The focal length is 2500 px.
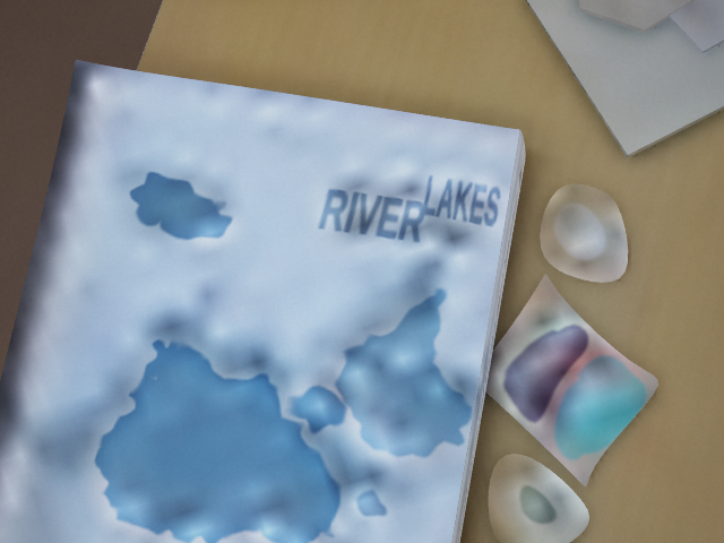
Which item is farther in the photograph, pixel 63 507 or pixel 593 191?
pixel 593 191

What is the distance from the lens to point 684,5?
1.18 meters

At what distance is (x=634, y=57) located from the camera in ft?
3.84

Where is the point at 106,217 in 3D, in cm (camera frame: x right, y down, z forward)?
(-11.5, -2.4, 112.3)

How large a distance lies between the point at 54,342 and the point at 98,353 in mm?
20

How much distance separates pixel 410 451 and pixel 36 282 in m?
0.18

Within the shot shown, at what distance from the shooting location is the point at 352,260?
1110 millimetres

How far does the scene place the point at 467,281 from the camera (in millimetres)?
1103

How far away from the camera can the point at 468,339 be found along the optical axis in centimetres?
109.2

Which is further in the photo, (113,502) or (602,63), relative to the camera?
(602,63)

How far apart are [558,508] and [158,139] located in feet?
0.80

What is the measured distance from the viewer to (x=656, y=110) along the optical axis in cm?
115.9

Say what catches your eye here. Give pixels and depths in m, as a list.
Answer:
- square sticker (544, 341): 1.122 m
- off-white sticker (529, 511): 1.093 m

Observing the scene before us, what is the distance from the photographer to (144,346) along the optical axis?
43.34 inches

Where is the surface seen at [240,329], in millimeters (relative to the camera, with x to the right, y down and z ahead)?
(-54, 26, 1102)

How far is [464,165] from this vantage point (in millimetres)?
1122

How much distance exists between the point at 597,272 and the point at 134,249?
0.688ft

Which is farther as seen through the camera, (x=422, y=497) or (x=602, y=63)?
(x=602, y=63)
